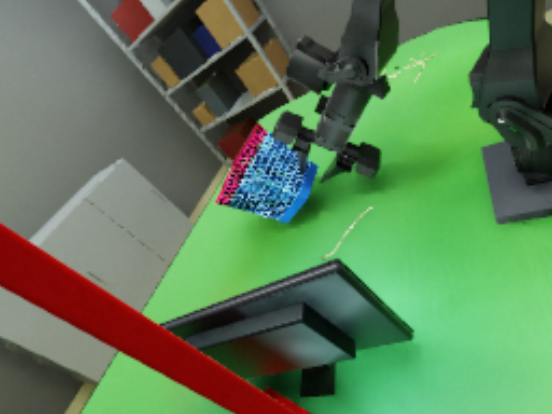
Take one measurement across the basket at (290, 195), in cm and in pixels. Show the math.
True span ≈ 14.8 cm
Edge pixels: (233, 161), (303, 204)
Apparent span = √((303 - 233)² + (204 - 161)²) = 82 px
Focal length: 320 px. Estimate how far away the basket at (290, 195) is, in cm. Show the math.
Distance from the camera = focal length · true span / apparent span = 320 · 14.8 / 82 = 57.8 cm
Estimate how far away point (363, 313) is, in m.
0.30
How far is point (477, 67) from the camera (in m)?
0.33
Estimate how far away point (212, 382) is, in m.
0.28
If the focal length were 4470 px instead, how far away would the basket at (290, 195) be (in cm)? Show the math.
Distance from the camera = focal length · true span / apparent span = 4470 · 14.8 / 82 = 806.8 cm
